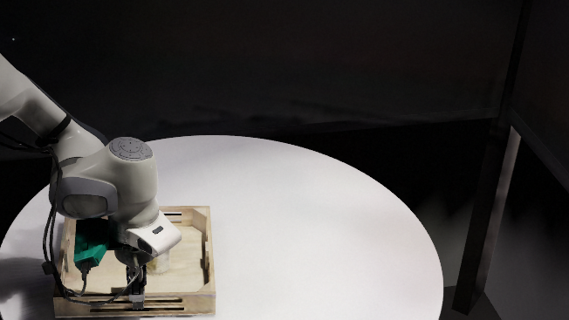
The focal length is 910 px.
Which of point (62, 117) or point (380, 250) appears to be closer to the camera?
point (62, 117)

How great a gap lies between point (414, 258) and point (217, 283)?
0.42 meters

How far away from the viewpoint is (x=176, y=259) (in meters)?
1.84

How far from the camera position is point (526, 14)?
262.9cm

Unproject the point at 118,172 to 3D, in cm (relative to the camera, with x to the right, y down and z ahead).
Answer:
(-26.9, 2.0, 146.5)

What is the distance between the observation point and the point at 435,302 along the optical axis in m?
1.79

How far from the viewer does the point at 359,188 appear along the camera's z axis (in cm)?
209.4

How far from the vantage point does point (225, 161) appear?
7.036 feet

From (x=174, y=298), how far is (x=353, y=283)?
14.58 inches

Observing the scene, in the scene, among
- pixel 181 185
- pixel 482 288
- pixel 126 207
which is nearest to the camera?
pixel 126 207

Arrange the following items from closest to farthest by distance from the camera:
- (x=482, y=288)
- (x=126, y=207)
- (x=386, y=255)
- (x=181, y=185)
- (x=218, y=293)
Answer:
(x=126, y=207)
(x=218, y=293)
(x=386, y=255)
(x=181, y=185)
(x=482, y=288)

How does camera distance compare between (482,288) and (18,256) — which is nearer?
(18,256)

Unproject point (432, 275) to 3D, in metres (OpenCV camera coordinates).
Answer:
(0.304, 0.237, 1.862)

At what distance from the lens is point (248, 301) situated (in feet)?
5.76

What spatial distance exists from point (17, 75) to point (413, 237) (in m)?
0.94

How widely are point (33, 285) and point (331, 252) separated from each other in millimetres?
606

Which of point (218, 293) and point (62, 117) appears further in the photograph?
point (218, 293)

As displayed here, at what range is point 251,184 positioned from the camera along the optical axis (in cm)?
207.7

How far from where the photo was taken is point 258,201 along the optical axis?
2.02m

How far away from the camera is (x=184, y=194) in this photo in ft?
6.64

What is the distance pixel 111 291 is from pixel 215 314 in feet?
0.69

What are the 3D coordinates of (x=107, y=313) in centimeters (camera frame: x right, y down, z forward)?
(-33.0, 28.7, 168.2)

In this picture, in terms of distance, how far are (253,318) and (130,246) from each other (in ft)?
0.99
